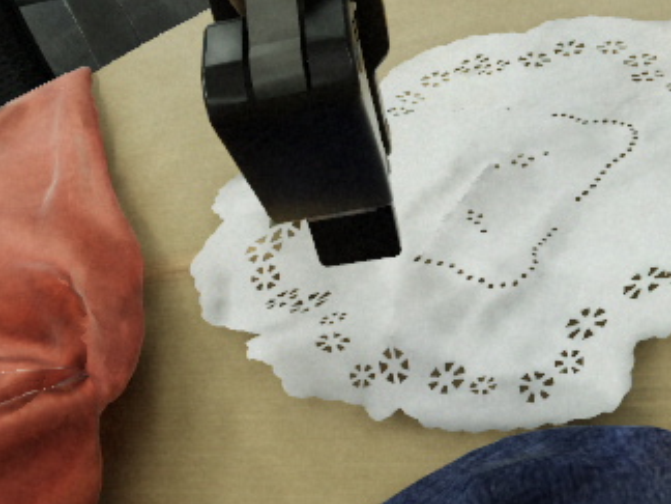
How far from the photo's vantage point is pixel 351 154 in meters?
0.20

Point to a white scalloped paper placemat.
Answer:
[578,270]

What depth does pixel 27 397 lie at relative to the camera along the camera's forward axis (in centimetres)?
36.7

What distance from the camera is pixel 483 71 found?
1.669ft

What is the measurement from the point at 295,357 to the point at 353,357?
23 millimetres

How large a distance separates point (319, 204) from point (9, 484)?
0.597ft

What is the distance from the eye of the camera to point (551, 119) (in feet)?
1.45

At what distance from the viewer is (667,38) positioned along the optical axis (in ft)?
1.55

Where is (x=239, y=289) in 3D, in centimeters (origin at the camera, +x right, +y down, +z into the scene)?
(-4.0, 1.5, 44.3)

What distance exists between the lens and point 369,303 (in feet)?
1.31

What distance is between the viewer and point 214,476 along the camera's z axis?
397 millimetres

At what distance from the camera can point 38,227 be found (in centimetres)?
49.8

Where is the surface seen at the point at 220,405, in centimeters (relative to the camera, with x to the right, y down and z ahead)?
(-4.5, 6.0, 42.1)
